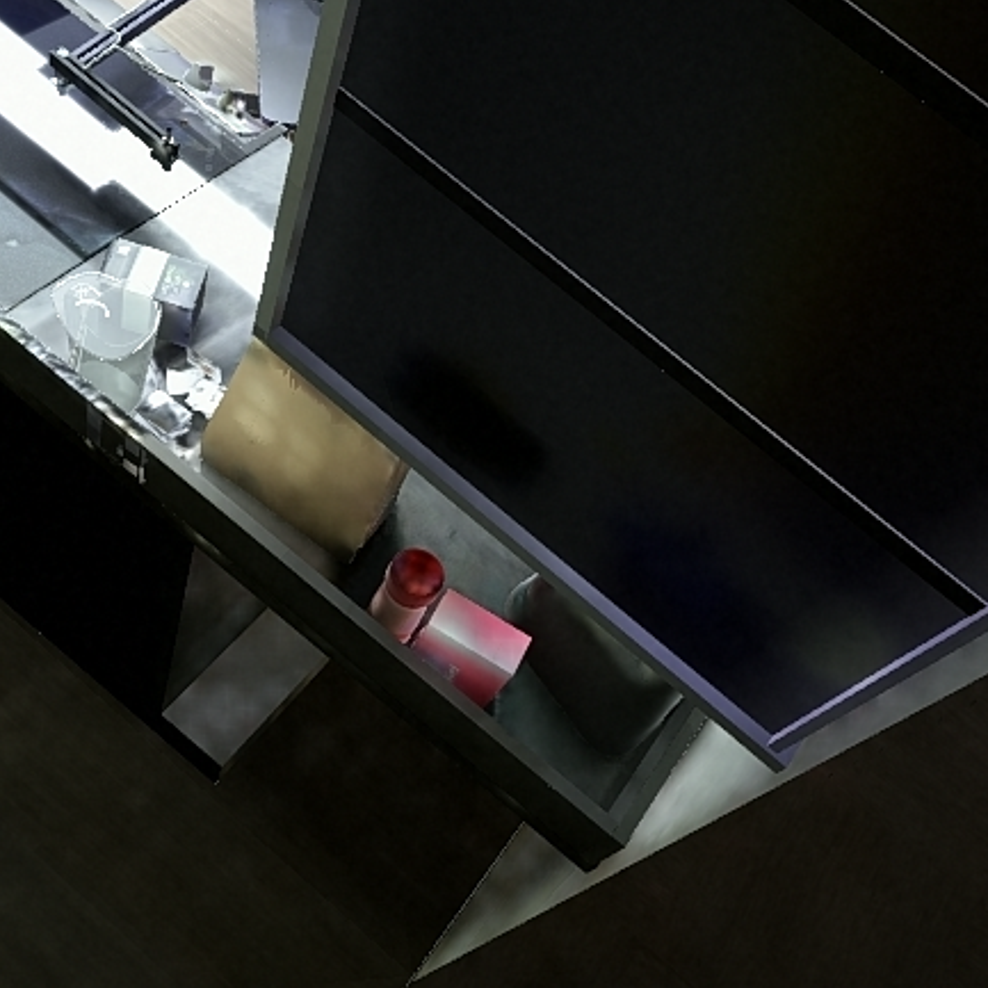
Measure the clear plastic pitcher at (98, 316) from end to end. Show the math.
Actual size ≈ 12.1 cm
Opposite edges: (67, 332), (150, 291)
Apparent size = sqrt((150 - 67)^2 + (332 - 291)^2) = 93 px
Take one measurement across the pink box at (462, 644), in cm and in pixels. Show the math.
Actual size ≈ 12.0 cm
Opposite edges: (426, 621), (510, 675)
Apparent size = sqrt((510 - 426)^2 + (675 - 621)^2) = 100 px
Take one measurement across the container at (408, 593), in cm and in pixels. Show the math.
Actual size ≈ 5.9 cm
Opposite edges: (385, 578), (426, 604)
Apparent size = sqrt((426 - 385)^2 + (604 - 578)^2) = 49 px
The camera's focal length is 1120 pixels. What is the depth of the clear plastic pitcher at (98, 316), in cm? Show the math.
Distance = focal length * actual size / apparent size = 1120 * 12.1 / 93 = 145.7 cm
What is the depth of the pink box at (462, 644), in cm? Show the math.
Distance = focal length * actual size / apparent size = 1120 * 12.0 / 100 = 134.4 cm
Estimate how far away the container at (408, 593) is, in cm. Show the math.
Distance = focal length * actual size / apparent size = 1120 * 5.9 / 49 = 134.9 cm
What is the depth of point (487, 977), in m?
2.17
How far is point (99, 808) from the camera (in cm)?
210.6
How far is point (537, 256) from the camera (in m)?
0.85
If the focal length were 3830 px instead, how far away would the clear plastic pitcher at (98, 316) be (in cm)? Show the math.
Distance = focal length * actual size / apparent size = 3830 * 12.1 / 93 = 498.3 cm
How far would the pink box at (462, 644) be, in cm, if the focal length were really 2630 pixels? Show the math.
Distance = focal length * actual size / apparent size = 2630 * 12.0 / 100 = 315.6 cm
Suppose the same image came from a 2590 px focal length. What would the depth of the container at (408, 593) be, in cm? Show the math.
Distance = focal length * actual size / apparent size = 2590 * 5.9 / 49 = 311.9 cm
